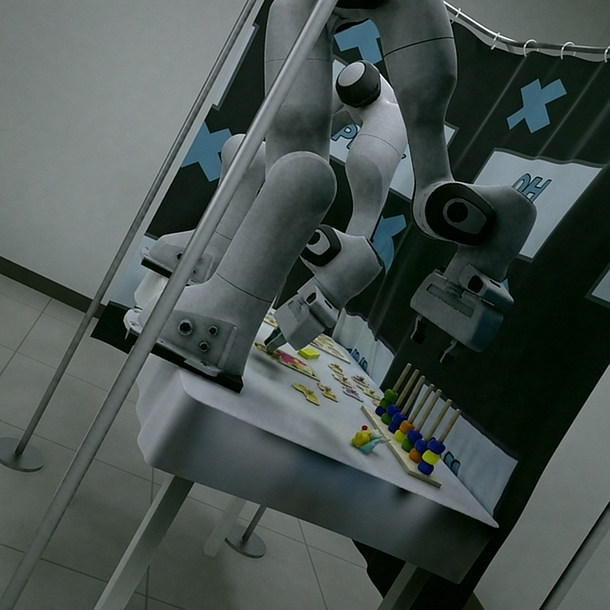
How far from the camera would you say the wooden animal peg puzzle board at x=319, y=342 is? Give it in m. Roughly is fine.
roughly 2.0 metres
Tell me how far into the scene point x=599, y=597 sits, measured from the camera. Give it in m. Roughly is fine.
roughly 2.2 metres
between point x=607, y=430 and the wooden bead counting stand at x=410, y=470 which is further from camera
point x=607, y=430
Check whether the distance from the camera to point x=411, y=473 exceeds 2.9 metres.
nope
Compared with point x=309, y=608, is point x=409, y=524 farther from the camera?
nope
How far is the wooden animal peg puzzle board at x=319, y=342 from the wooden bead counting stand at x=410, y=470? Give it in m. Roughly is fine.
roughly 0.7 metres
At what distance from the camera does point x=396, y=466 appear? Give it in m. Roughly is fine.
roughly 1.3 metres
